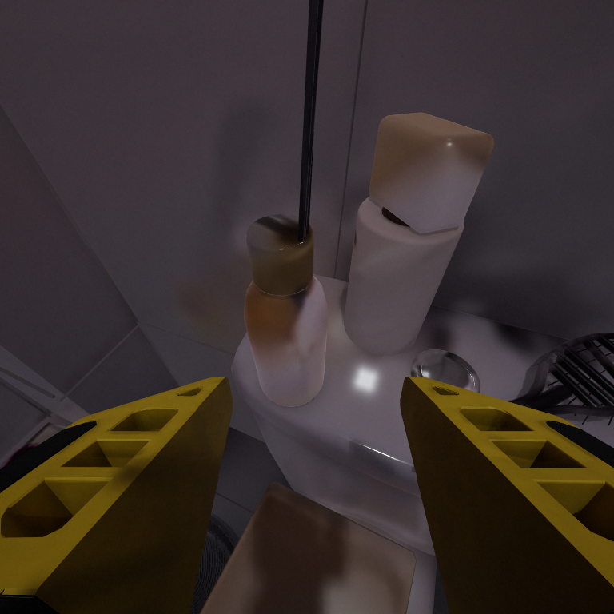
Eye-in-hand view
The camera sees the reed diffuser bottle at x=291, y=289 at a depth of 13.9 centimeters.
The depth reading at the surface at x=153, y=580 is 5.2 centimeters.
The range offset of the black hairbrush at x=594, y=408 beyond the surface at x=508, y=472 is 14.4 centimeters.
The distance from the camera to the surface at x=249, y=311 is 15.4 centimeters.
